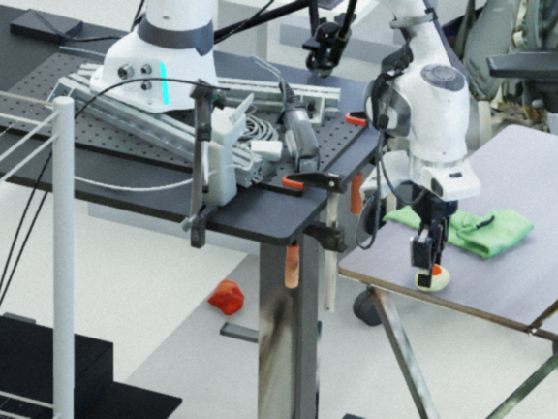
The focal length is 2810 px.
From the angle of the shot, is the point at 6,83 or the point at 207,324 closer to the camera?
the point at 6,83

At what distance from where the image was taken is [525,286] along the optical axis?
4435 mm

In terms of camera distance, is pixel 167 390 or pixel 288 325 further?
pixel 167 390

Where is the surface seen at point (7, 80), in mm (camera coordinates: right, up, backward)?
(-479, 226, -4965)

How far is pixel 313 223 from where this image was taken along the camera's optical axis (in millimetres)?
4628

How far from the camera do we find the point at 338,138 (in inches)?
187.73

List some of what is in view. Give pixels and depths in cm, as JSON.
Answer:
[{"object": "pale yellow ball", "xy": [440, 277], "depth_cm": 440.4}, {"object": "green towel", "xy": [497, 223], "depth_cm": 457.3}]

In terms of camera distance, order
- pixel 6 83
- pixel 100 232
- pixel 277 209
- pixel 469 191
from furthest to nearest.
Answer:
pixel 100 232
pixel 6 83
pixel 277 209
pixel 469 191

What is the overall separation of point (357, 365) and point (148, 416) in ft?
1.88

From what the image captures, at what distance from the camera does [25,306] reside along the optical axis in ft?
18.94

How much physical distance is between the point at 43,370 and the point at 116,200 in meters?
0.68

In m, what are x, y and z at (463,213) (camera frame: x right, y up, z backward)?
(0.303, -0.007, -4.613)

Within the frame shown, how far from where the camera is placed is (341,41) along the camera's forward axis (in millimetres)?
4949

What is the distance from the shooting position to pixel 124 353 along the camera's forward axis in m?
5.61

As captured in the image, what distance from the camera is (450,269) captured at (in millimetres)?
4479

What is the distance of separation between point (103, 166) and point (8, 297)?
1.18 meters

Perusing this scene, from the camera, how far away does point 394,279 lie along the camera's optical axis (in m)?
4.44

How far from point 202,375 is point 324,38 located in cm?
89.6
